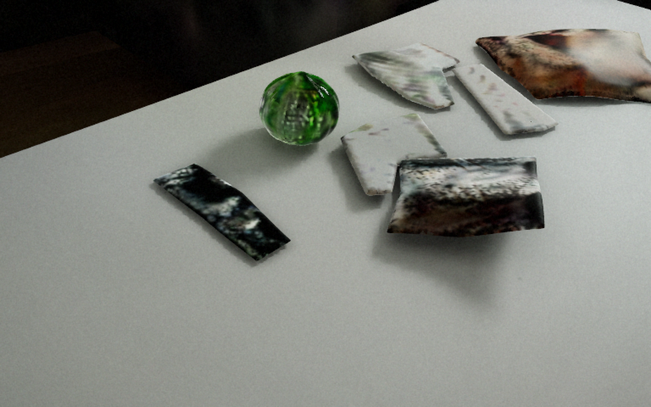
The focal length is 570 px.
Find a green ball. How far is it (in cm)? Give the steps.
Position in the image: (306, 122)
Endpoints: (262, 95), (337, 123)
Size in the image = sqrt((337 - 262)**2 + (123 - 95)**2) = 80 px
Real size ~ 6.2 cm
Depth = focal length * real size / size in the image = 570 * 6.2 / 80 = 44.2 cm
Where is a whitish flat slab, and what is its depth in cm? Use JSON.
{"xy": [390, 137], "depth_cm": 45.9}
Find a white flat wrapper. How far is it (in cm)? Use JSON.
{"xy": [412, 64], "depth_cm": 56.8}
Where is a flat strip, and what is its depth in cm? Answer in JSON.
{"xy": [242, 231], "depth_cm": 36.1}
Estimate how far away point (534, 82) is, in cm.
56.3
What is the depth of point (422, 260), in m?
0.359
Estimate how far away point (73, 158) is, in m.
0.418
